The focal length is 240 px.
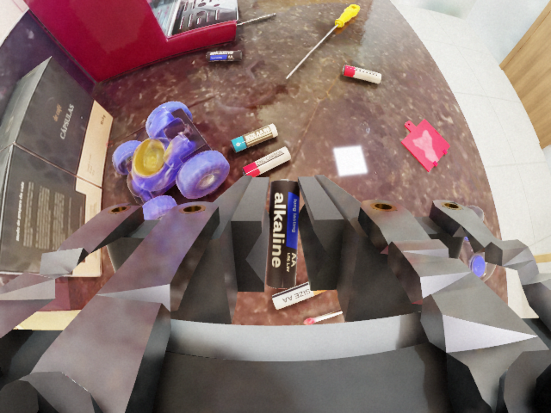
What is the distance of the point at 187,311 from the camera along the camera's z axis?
52 millimetres

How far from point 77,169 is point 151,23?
0.209 m

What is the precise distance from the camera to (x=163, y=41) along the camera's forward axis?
265 millimetres

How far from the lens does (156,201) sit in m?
0.204

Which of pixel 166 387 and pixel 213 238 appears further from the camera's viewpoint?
pixel 213 238

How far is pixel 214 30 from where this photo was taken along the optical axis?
0.268 metres

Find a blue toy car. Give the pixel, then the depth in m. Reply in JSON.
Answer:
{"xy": [170, 145], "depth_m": 0.187}

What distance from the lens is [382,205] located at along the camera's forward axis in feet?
0.168

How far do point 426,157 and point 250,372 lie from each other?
0.294 metres

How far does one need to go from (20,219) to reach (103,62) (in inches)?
10.76

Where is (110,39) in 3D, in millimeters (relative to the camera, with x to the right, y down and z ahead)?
(-230, -234, 228)

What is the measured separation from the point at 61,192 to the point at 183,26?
0.279 metres

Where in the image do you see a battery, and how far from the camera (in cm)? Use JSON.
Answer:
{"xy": [282, 300], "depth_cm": 20.4}

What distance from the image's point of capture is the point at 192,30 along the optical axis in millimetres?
268

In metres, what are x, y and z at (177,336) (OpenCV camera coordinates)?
(-0.011, 0.014, 0.023)

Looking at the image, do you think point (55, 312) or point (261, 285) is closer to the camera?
point (261, 285)

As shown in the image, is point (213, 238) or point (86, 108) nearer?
point (213, 238)

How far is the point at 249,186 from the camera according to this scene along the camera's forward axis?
93 millimetres

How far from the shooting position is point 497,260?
0.093 feet

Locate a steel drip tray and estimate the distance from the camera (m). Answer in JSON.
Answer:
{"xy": [231, 15], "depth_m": 0.269}

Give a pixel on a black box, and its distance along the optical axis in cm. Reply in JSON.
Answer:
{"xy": [41, 113], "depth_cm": 14.9}
